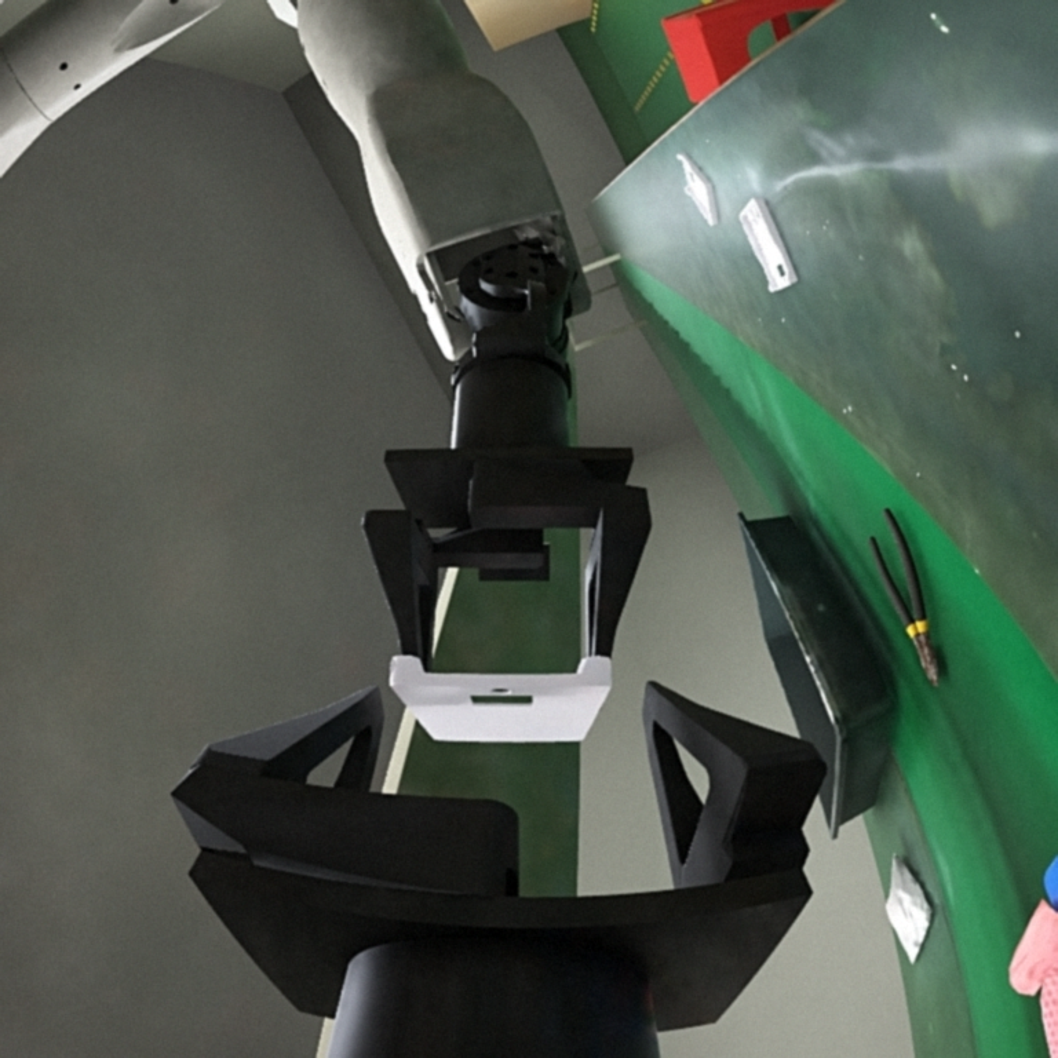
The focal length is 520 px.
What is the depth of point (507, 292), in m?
0.249
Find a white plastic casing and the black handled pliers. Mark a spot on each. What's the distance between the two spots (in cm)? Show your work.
White plastic casing: pixel (558, 711), depth ≈ 17.3 cm
Black handled pliers: pixel (919, 609), depth ≈ 34.1 cm
Gap across the image ≈ 31.1 cm
Depth gap = 34.1 − 17.3 = 16.8 cm
Distance = √(gap across the image² + depth gap²) = √(31.1² + 16.8²) = 35.3 cm
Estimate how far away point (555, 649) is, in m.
0.783
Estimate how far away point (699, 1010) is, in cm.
7.5
